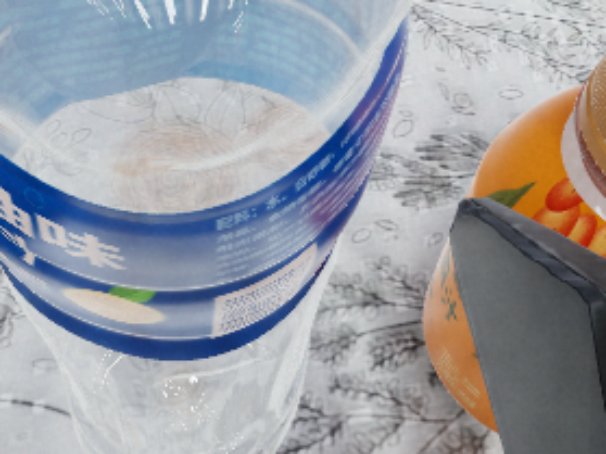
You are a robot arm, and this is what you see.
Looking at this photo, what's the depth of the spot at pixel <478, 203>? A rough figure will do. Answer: ~15 cm
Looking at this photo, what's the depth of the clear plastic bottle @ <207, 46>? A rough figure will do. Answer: ~7 cm
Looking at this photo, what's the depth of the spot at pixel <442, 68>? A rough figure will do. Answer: ~30 cm
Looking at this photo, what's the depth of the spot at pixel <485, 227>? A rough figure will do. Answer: ~14 cm
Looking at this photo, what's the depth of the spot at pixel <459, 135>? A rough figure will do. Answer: ~29 cm
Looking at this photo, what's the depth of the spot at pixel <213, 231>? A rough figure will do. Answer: ~10 cm
